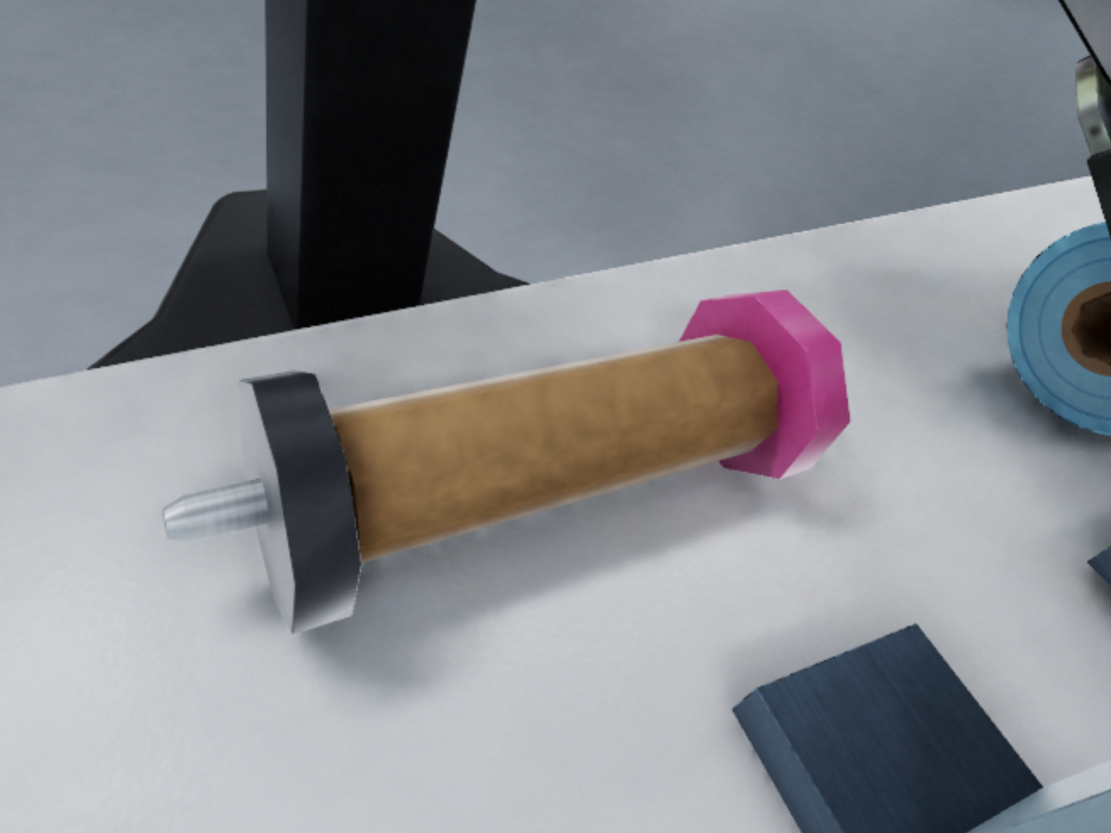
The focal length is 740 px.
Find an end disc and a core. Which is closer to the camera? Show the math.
End disc: at (811, 404), depth ~ 17.8 cm
Core: at (406, 472), depth ~ 14.4 cm
Compare the depths: 14.4 < 17.8
Closer to the camera: core
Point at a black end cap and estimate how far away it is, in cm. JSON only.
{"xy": [285, 470], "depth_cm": 12.5}
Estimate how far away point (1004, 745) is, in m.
0.152
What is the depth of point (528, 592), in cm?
17.1
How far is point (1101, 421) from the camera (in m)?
0.236
